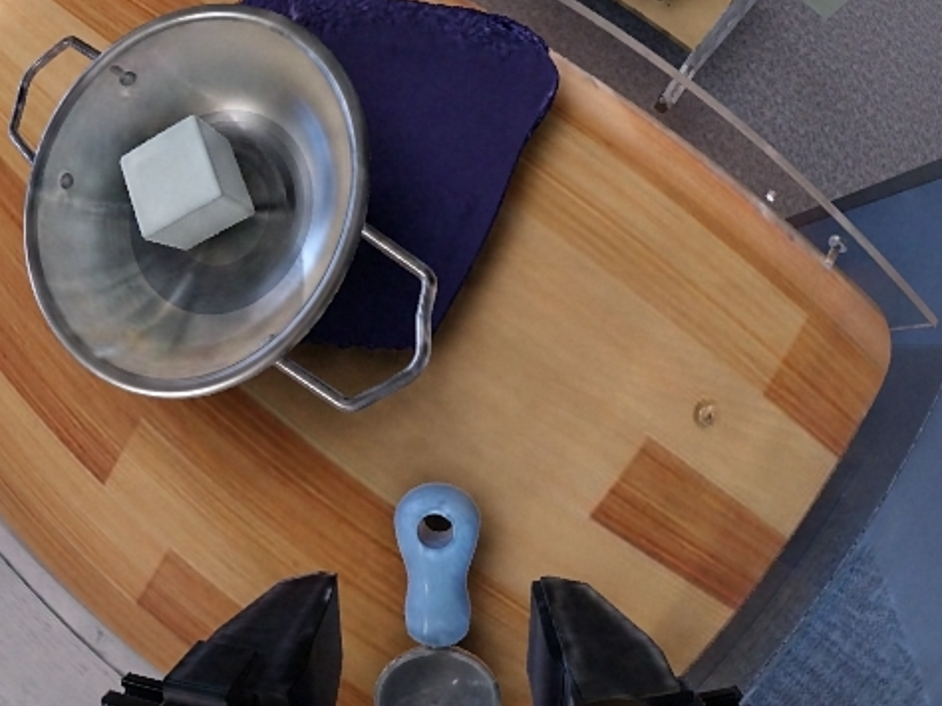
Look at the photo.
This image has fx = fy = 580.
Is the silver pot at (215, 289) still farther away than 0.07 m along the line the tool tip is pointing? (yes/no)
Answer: No
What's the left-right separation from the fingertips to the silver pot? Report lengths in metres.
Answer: Left 0.062 m
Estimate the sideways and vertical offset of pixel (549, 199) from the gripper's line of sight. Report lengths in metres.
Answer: Right 0.031 m, up 0.100 m
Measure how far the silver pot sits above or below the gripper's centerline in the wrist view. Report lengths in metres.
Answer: Up 0.074 m
